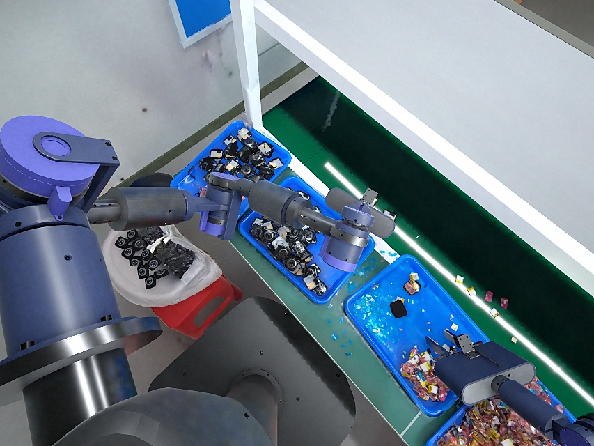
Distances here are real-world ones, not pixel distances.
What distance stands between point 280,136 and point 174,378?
0.927 metres

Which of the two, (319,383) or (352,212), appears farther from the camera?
(319,383)

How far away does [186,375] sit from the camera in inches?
40.78

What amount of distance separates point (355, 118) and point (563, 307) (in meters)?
0.818

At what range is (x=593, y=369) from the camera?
2.665 feet

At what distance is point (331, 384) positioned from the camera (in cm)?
105.9

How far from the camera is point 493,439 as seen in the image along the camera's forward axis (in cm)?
69.7

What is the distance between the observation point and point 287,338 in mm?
1103

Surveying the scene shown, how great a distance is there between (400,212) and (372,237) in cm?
14.3

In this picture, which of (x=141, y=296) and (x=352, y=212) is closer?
(x=352, y=212)

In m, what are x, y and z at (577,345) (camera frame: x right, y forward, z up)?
(0.733, 0.831, -0.320)

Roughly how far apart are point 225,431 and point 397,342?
619 mm

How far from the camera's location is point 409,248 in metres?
0.898

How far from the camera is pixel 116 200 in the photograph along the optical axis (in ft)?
1.621

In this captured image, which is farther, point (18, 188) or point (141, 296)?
point (141, 296)

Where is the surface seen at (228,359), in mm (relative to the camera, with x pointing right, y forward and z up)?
(-250, 1064, -491)

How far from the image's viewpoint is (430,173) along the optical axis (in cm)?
99.4
